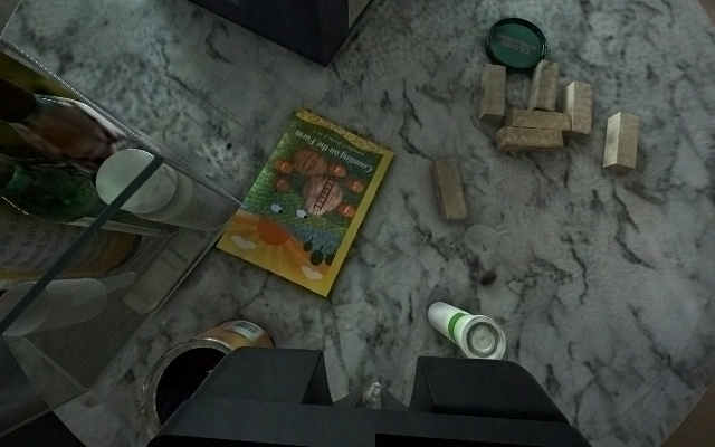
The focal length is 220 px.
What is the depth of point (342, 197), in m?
0.26
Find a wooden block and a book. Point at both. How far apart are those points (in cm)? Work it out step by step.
Wooden block: at (450, 180), depth ≈ 25.9 cm
Book: at (320, 161), depth ≈ 26.2 cm
Offset in the image plane ≈ 15.9 cm
Depth offset = 26.2 - 25.9 = 0.3 cm
Straight-line distance = √(offset in the image plane² + depth offset²) = √(15.9² + 0.3²) = 15.9 cm
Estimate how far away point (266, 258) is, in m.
0.24
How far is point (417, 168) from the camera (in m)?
0.28
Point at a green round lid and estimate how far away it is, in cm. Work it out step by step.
Pixel: (526, 46)
Edge pixels: (489, 29), (541, 60)
Apparent size = √((541 - 489)² + (60 - 29)²) = 61 px
Physical size ≈ 8.4 cm
Distance = focal length × physical size / apparent size = 220 × 8.4 / 61 = 30.3 cm
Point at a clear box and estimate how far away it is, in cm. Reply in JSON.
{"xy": [95, 326], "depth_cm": 17.9}
